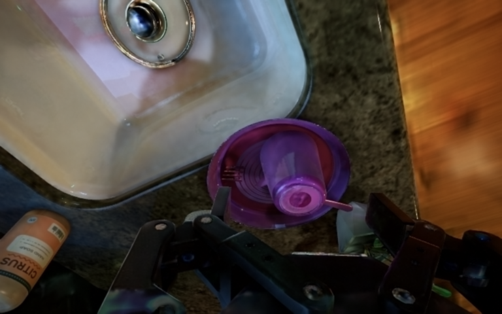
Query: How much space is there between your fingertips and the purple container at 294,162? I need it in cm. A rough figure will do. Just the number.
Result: 10
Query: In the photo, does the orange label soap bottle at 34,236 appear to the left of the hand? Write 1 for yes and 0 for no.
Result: 1
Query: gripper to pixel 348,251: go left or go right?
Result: right
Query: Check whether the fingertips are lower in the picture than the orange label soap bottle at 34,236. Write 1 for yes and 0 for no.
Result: 0
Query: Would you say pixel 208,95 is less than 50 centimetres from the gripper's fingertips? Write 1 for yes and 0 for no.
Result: 1
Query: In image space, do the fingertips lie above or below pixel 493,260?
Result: above
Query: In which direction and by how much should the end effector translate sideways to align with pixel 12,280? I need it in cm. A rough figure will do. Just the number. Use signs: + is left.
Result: +31
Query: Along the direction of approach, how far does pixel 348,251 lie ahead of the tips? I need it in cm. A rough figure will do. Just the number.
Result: 15
